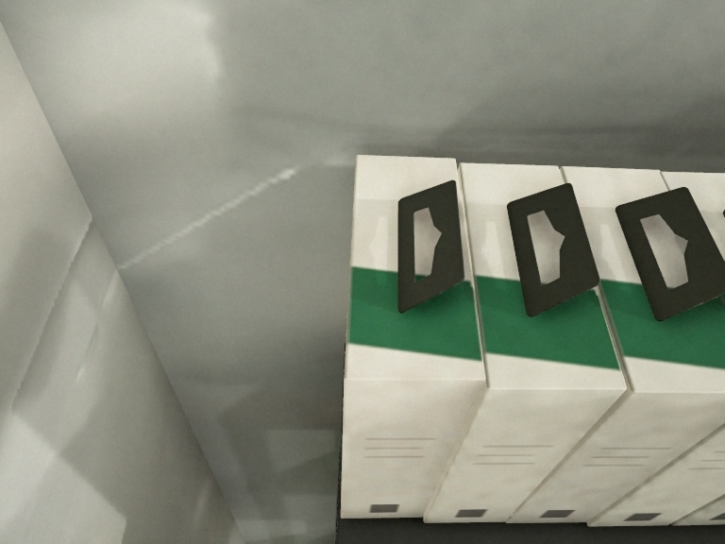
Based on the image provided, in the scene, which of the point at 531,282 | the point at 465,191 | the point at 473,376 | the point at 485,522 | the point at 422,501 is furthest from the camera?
the point at 485,522

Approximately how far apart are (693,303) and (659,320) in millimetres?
11

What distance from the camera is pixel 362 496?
0.257 m

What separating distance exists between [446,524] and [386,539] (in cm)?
3.3

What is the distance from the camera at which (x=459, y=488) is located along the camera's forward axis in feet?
0.792

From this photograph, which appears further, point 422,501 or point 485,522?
point 485,522

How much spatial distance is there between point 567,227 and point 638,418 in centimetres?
6.9

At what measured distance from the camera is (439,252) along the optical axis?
0.604 feet

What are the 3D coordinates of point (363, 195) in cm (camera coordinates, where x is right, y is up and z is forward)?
(0.1, 3.0, 21.5)

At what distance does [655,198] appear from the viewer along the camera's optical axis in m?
0.206

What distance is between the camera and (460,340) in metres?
0.175

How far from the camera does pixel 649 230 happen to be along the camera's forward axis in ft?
0.685

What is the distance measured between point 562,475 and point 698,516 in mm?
106

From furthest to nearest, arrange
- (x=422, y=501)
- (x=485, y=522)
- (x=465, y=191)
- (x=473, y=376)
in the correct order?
(x=485, y=522) > (x=422, y=501) > (x=465, y=191) > (x=473, y=376)

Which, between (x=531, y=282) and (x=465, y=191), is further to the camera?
(x=465, y=191)

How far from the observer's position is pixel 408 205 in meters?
0.209

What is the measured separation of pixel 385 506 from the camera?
27.1 centimetres

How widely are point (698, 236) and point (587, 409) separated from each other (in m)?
0.072

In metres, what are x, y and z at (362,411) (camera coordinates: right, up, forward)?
(0.000, -0.047, 0.183)

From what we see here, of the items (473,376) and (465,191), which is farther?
(465,191)

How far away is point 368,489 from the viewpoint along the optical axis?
249mm

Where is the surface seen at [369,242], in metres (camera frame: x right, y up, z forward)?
(0.003, 0.011, 0.200)

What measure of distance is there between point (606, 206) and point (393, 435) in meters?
0.123
